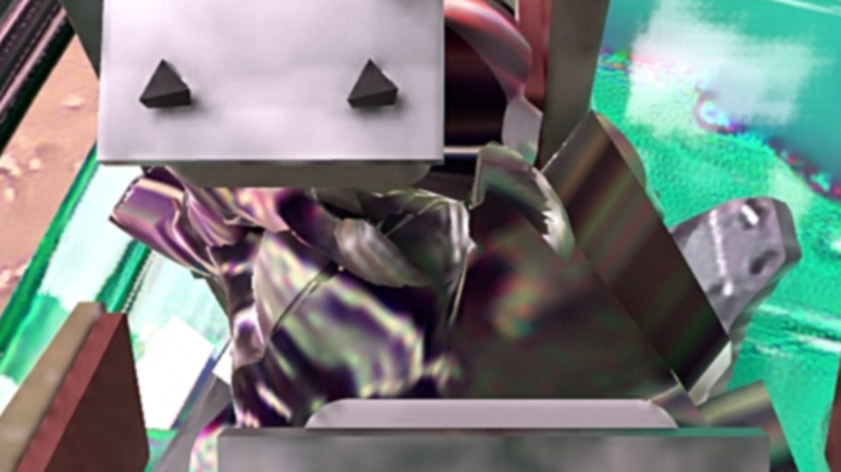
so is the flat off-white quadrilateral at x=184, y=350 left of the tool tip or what yes
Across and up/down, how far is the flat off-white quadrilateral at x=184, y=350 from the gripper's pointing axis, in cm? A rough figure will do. left by 9, down by 10
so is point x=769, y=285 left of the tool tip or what no
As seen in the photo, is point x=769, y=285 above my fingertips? yes
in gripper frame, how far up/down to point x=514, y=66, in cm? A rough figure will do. up by 4
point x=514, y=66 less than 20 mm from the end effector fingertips no
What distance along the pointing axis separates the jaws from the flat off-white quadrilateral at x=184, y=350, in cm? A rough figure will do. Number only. 17
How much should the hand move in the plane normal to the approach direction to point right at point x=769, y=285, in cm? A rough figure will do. right by 7, down by 7
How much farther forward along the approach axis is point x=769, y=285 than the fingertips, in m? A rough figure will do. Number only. 0.14
